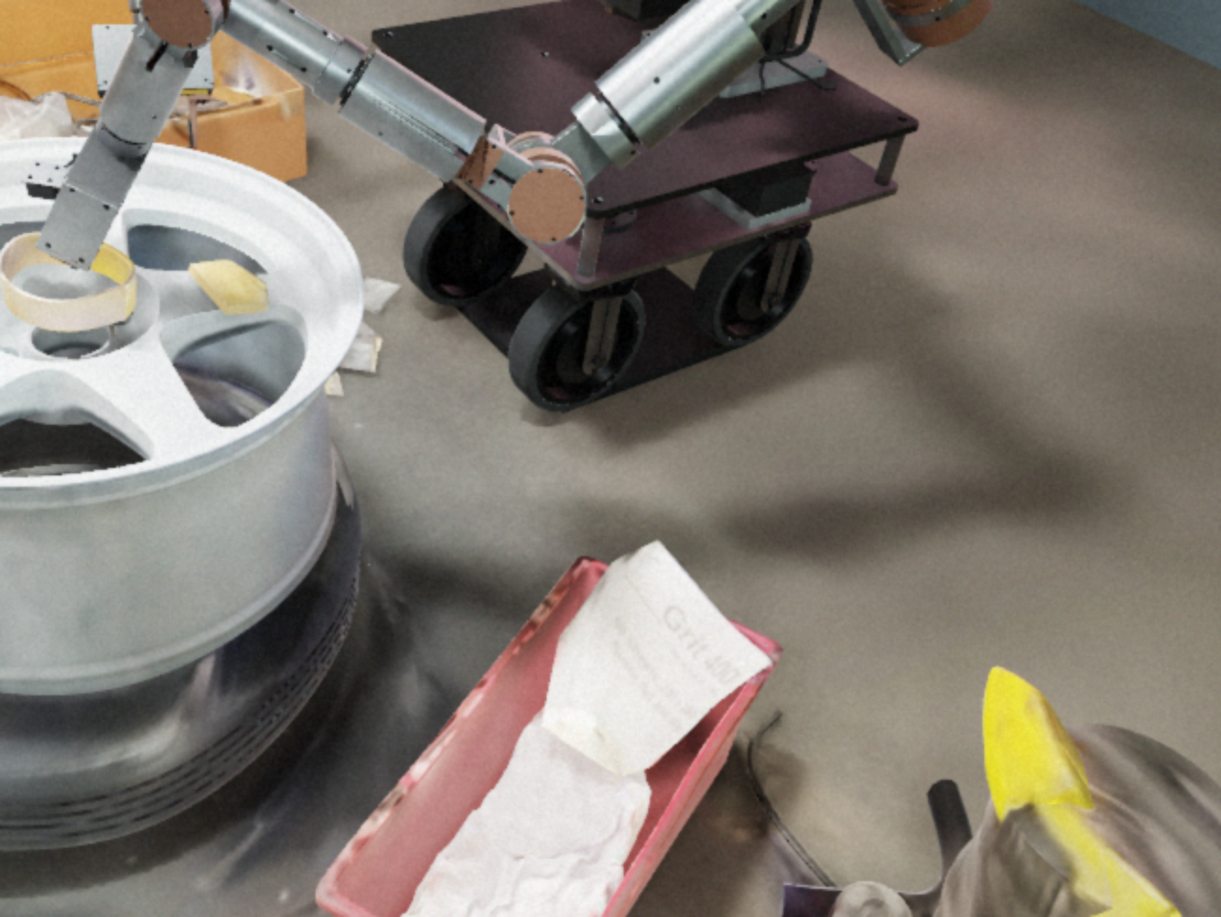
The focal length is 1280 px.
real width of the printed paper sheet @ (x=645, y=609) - 0.190 meters
